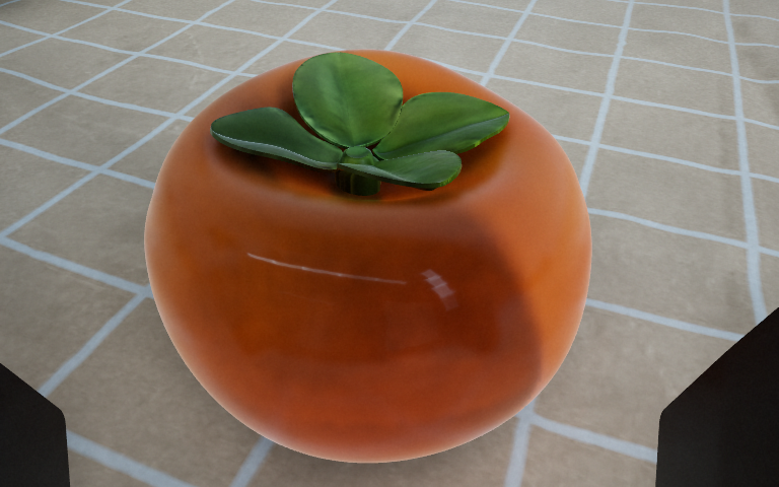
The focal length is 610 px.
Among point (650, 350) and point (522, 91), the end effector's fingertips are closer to point (650, 350).
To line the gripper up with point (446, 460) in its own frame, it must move 2.1 centimetres down.
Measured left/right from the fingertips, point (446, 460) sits 1.4 centimetres right.
